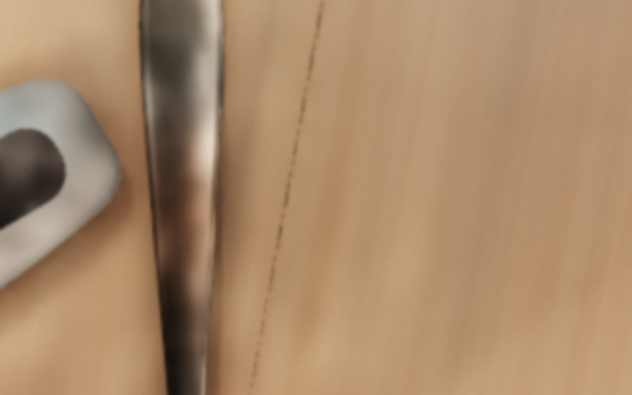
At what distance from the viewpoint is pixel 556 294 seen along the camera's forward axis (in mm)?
180

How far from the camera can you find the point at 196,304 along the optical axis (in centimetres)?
16.7

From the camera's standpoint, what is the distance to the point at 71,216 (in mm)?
161

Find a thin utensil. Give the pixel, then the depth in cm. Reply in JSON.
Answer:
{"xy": [171, 77], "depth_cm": 16.9}

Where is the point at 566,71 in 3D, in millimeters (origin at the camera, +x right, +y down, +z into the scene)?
(51, -26, 180)

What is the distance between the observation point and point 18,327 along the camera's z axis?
0.563 feet

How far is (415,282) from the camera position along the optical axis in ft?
0.584

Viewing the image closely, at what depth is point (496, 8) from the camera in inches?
7.02

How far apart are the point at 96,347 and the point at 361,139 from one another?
68 millimetres

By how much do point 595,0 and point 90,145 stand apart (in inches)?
4.12

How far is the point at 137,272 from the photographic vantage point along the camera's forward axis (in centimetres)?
17.3

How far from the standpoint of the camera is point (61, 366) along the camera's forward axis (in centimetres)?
17.3

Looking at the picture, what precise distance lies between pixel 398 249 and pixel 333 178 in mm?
20

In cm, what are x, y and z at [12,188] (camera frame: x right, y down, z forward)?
(-5.6, -0.2, 15.8)

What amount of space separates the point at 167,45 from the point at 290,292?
0.055 metres
